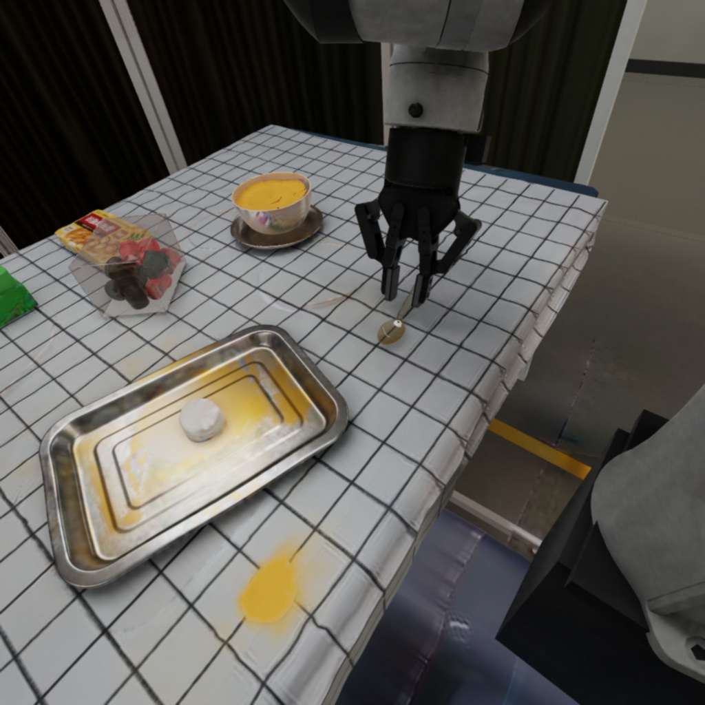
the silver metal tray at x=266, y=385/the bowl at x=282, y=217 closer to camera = the silver metal tray
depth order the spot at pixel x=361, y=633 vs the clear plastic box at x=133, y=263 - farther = the clear plastic box at x=133, y=263
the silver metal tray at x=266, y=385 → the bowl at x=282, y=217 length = 26.4 centimetres
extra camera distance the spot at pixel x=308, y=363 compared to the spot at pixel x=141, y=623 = 13.4 centimetres
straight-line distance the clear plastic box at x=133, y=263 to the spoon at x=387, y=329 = 29.8 centimetres
